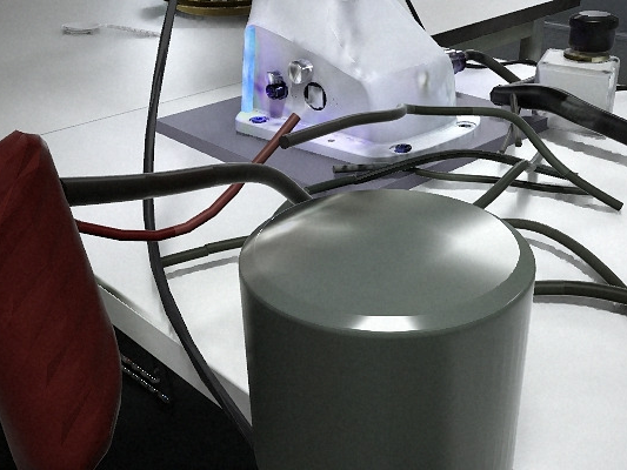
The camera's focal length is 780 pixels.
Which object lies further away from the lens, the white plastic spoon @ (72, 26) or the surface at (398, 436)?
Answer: white plastic spoon @ (72, 26)
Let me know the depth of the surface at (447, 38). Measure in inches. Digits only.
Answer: 45.7
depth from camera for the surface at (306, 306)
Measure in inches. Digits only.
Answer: 10.1
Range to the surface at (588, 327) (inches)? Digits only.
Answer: 16.5
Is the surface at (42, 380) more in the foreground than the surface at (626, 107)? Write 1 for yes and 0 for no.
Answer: 1
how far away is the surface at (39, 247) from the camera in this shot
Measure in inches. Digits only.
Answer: 8.2
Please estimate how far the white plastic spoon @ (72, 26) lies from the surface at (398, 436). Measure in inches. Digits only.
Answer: 41.9
